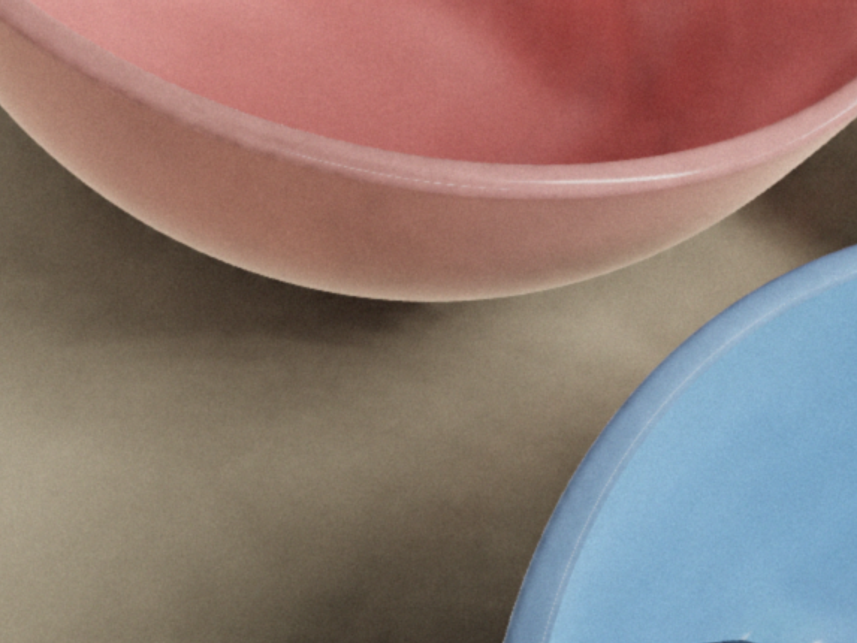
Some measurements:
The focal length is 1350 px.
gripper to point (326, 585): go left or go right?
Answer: Left
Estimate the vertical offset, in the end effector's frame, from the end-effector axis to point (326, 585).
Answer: 2.4cm down
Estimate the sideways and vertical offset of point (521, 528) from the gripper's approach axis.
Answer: 0.6cm right, then 2.2cm down
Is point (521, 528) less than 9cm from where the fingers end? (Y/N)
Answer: Y
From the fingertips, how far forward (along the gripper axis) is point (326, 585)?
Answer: 5.3cm
